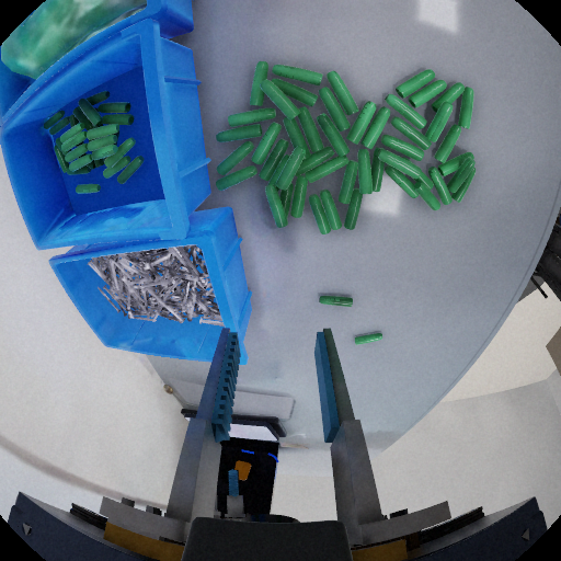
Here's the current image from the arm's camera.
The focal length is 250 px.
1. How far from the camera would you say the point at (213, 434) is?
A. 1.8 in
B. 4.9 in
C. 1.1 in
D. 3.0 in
D. 3.0 in
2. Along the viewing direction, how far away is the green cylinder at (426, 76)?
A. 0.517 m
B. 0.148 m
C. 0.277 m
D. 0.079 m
D. 0.079 m
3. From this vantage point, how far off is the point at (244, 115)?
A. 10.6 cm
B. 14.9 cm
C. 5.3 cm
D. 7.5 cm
A. 10.6 cm
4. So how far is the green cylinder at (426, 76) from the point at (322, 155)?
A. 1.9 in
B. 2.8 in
B. 2.8 in
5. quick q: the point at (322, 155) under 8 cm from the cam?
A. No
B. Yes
A. No
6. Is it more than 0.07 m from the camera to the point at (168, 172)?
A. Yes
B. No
A. Yes
